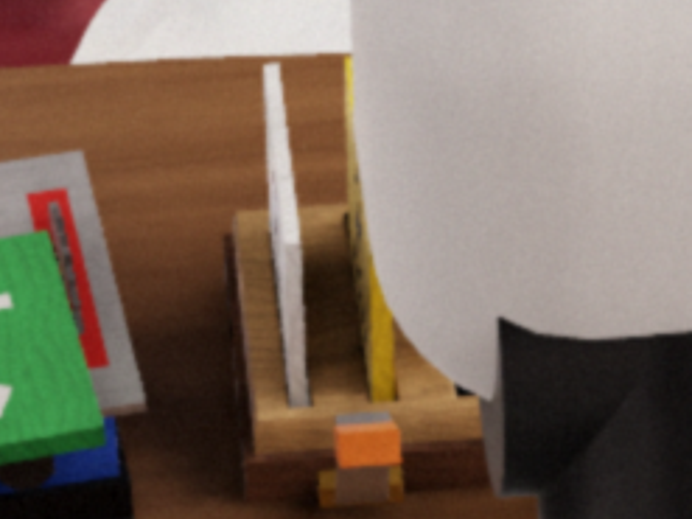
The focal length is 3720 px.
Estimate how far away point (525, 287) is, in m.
0.815
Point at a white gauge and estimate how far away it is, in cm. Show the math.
Position in the image: (289, 245)
Edge pixels: (268, 64), (302, 406)
Apparent size = √((302 − 268)² + (406 − 64)²) = 344 px
Actual size ≈ 13.7 cm
Depth = focal length × actual size ÷ apparent size = 3720 × 13.7 ÷ 344 = 148.2 cm
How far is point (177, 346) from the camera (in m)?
1.524
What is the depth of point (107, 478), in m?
1.433
